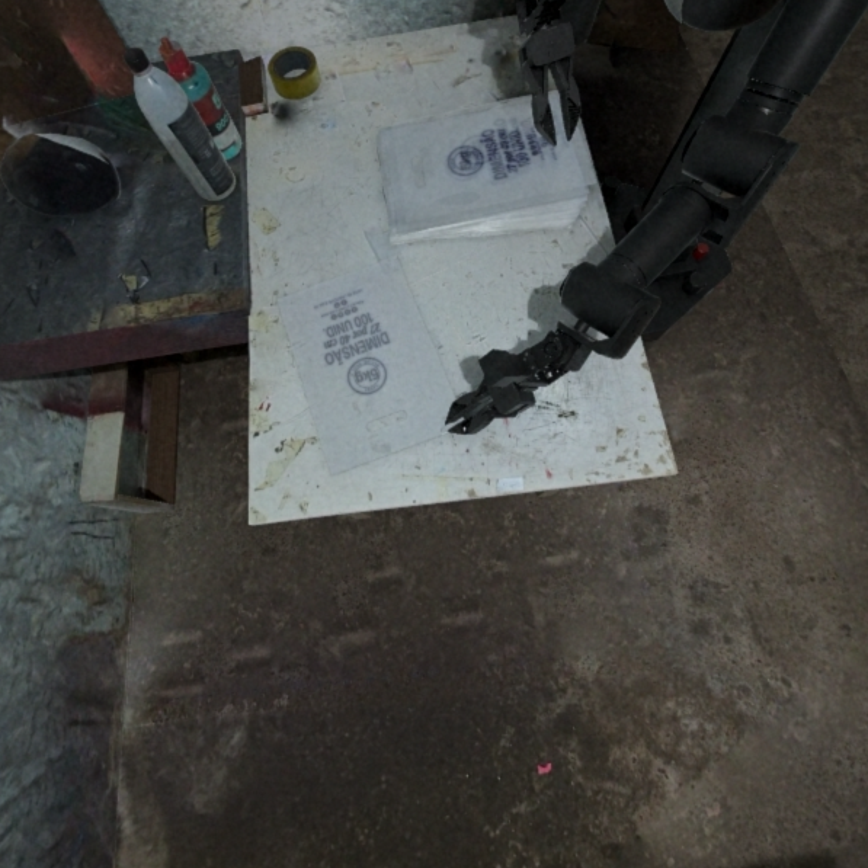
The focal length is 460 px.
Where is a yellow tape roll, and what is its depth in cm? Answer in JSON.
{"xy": [287, 60], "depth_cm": 113.7}
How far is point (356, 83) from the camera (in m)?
1.137
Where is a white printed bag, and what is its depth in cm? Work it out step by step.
Location: (461, 159)
Edge pixels: (389, 181), (574, 144)
Apparent size = √((574 - 389)² + (181 - 144)²) = 189 px
Physical size ≈ 40.7 cm
Distance = focal length × physical size / apparent size = 460 × 40.7 / 189 = 99.1 cm
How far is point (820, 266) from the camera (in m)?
1.738
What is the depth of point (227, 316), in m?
0.962
